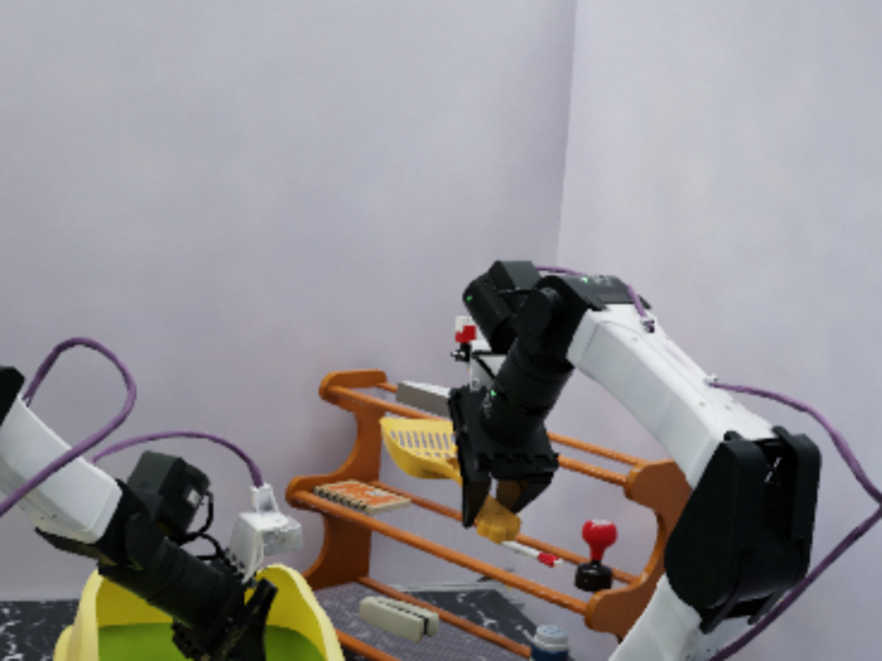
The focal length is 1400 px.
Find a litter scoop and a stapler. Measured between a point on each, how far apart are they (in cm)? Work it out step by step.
Litter scoop: pixel (442, 465), depth ≈ 136.0 cm
Stapler: pixel (411, 619), depth ≈ 168.8 cm
Difference in the image plane ≈ 21.2 cm
Depth difference = 168.8 − 136.0 = 32.8 cm
Total distance = √(difference in the image plane² + depth difference²) = √(21.2² + 32.8²) = 39.1 cm
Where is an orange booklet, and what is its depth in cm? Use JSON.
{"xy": [382, 504], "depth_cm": 174.5}
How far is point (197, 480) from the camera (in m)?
1.272
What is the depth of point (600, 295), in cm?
113.2
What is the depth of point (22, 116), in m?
1.641
